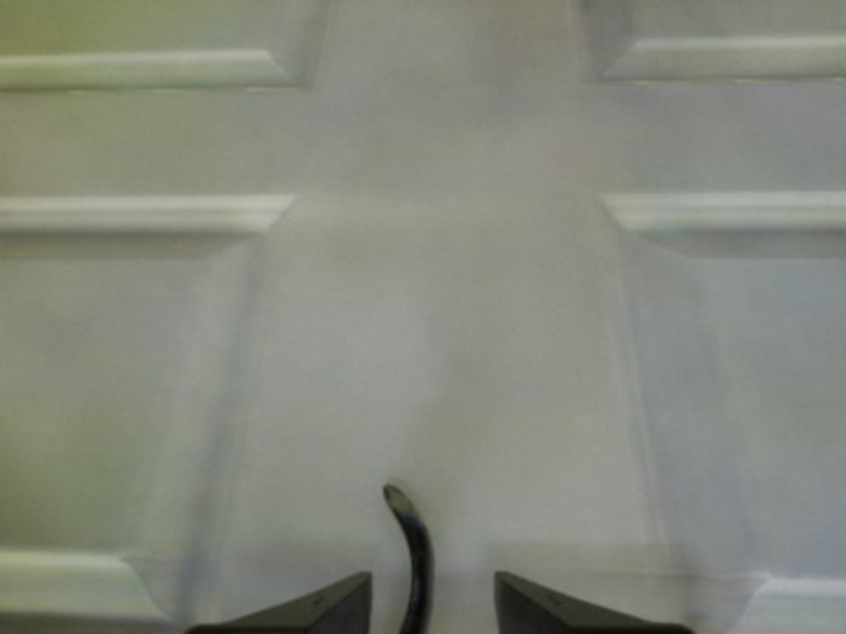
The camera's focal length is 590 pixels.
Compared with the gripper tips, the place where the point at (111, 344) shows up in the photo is higher.
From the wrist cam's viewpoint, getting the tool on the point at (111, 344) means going up.
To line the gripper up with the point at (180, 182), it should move 153mm left and 153mm up.
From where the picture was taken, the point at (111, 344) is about 306mm away.
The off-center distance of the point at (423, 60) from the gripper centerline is 3mm left.
